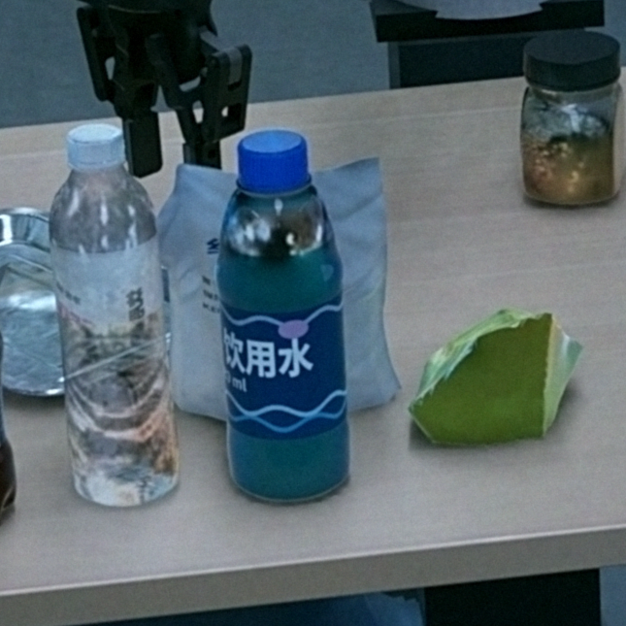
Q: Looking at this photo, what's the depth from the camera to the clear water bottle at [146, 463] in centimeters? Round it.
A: 208 cm
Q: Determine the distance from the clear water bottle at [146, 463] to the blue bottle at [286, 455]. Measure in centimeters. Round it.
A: 8 cm
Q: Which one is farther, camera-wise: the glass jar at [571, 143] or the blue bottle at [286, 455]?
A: the glass jar
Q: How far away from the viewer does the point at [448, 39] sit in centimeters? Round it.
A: 276 cm
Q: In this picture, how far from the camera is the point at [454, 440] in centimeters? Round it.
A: 214 cm
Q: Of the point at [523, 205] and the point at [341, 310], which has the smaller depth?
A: the point at [341, 310]
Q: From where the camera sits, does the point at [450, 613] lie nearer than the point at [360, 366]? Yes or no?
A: no
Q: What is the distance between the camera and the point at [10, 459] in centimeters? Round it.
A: 207 cm
